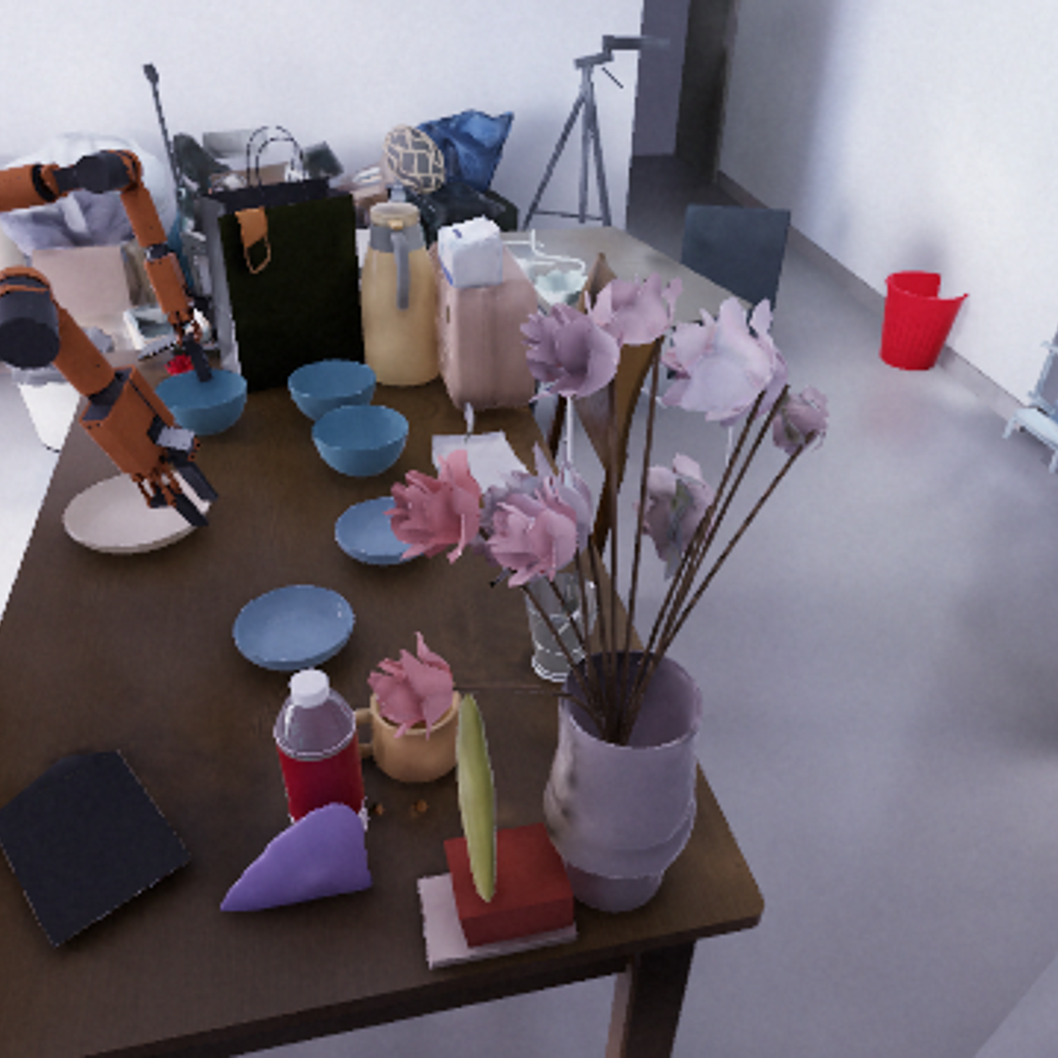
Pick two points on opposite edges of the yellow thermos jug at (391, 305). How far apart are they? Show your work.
Real size: about 12.4 cm
Edges: (361, 307), (434, 303)
Size in pixels = sqrt((434 - 361)^2 + (307 - 303)^2) = 73 px
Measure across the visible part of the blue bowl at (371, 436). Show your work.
Real size: about 13.2 cm
Edges: (314, 440), (405, 440)
Size in pixels = 405 - 314 = 91 px
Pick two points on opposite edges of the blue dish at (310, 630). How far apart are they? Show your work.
Real size: about 13.6 cm
Edges: (235, 627), (352, 627)
Size in pixels = 352 - 235 = 117 px
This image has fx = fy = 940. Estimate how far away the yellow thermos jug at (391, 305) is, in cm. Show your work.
Distance = focal length * real size / size in pixels = 940 * 12.4 / 73 = 159.7 cm
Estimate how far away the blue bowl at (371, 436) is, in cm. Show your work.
Distance = focal length * real size / size in pixels = 940 * 13.2 / 91 = 136.4 cm
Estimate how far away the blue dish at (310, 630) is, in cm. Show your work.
Distance = focal length * real size / size in pixels = 940 * 13.6 / 117 = 109.3 cm
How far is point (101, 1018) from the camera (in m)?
0.747
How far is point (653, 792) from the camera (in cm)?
73.0
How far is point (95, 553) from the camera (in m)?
1.246
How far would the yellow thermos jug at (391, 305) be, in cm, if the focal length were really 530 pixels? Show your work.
Distance = focal length * real size / size in pixels = 530 * 12.4 / 73 = 90.0 cm
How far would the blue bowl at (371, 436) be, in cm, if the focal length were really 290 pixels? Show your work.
Distance = focal length * real size / size in pixels = 290 * 13.2 / 91 = 42.1 cm
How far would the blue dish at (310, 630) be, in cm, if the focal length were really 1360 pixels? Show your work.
Distance = focal length * real size / size in pixels = 1360 * 13.6 / 117 = 158.1 cm
